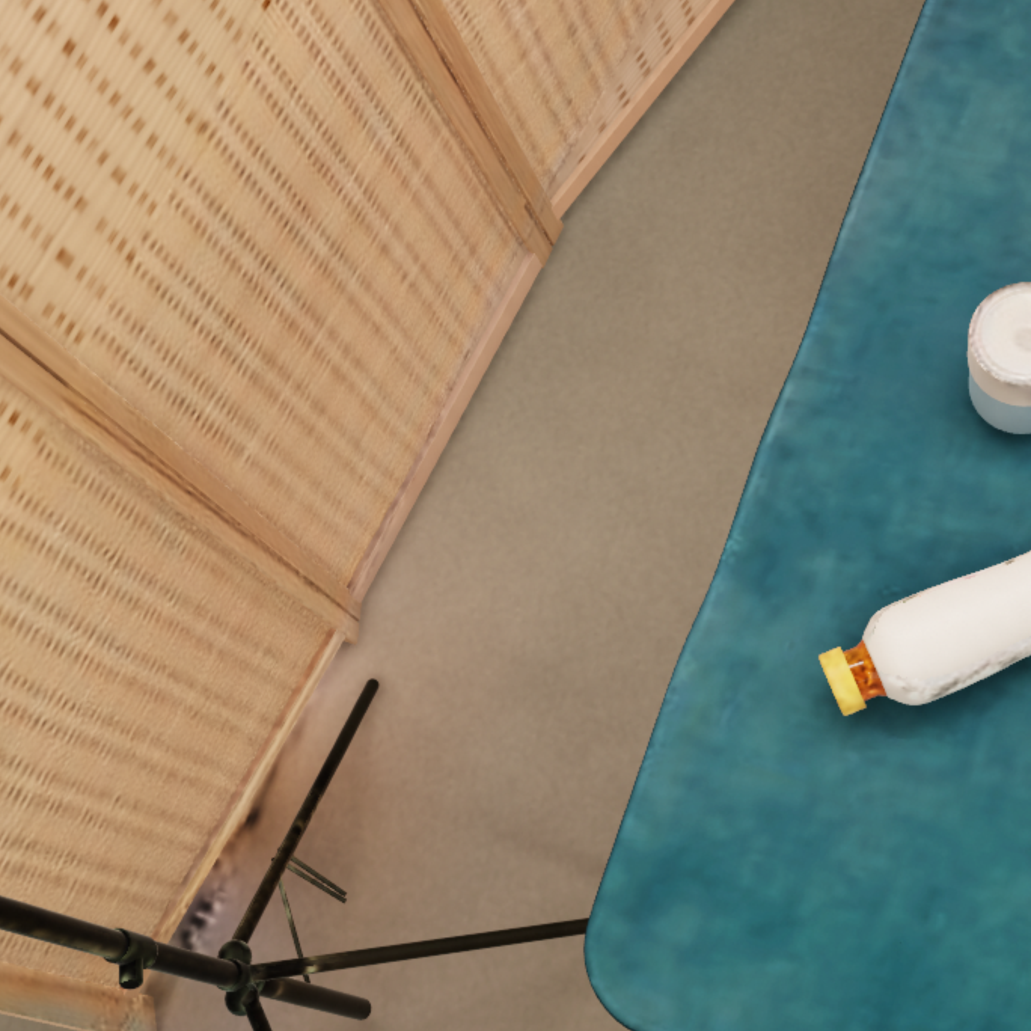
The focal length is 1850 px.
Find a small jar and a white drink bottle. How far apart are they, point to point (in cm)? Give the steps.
Small jar: at (1009, 419), depth ≈ 120.3 cm
White drink bottle: at (929, 654), depth ≈ 111.7 cm
Difference in the image plane ≈ 15.5 cm
Depth difference = 120.3 - 111.7 = 8.6 cm
Straight-line distance = sqrt(difference in the image plane^2 + depth difference^2) = sqrt(15.5^2 + 8.6^2) = 17.7 cm
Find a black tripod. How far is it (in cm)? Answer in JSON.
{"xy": [241, 974], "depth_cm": 157.0}
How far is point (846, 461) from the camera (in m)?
1.245
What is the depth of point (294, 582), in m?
1.912
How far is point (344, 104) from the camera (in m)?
1.731
